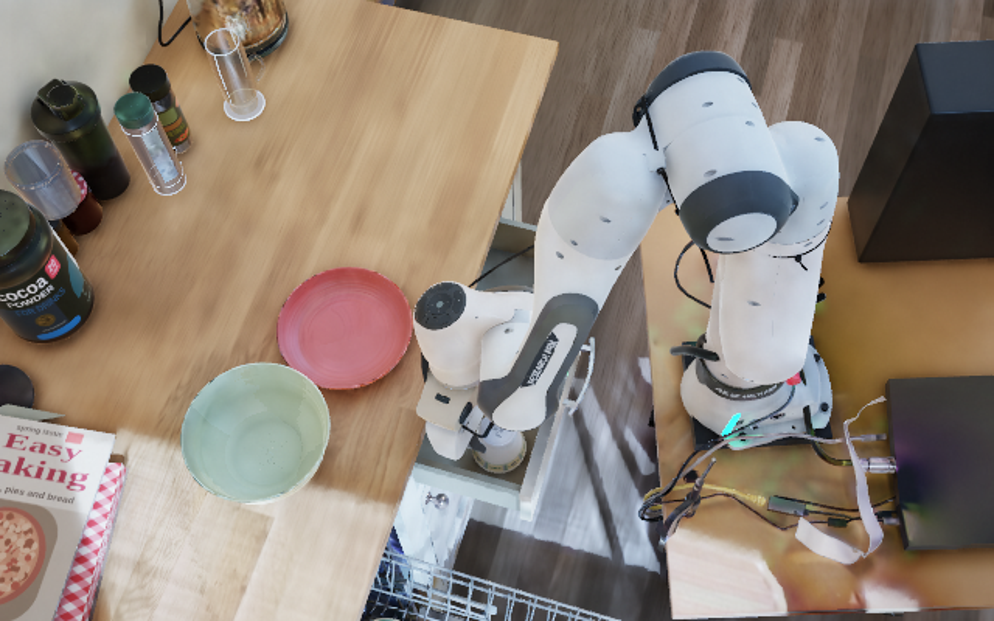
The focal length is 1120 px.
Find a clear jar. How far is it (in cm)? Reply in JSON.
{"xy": [36, 173], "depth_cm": 162.9}
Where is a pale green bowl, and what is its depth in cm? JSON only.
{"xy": [277, 443], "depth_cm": 153.8}
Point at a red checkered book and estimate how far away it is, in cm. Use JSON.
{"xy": [87, 578], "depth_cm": 144.7}
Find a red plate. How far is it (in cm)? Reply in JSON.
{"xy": [347, 334], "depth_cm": 162.0}
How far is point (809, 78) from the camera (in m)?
2.96
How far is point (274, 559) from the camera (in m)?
1.47
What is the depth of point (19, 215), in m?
1.46
